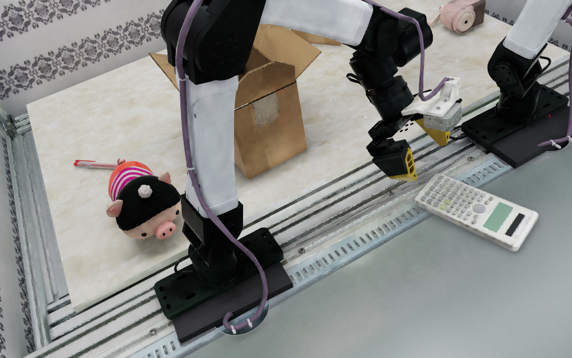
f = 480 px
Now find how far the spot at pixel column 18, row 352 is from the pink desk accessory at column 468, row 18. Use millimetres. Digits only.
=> 1117
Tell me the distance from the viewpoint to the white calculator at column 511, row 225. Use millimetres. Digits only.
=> 731
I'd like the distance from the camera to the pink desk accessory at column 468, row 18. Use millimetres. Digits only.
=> 1122
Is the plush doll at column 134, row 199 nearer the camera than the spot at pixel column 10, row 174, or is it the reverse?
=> plush doll at column 134, row 199
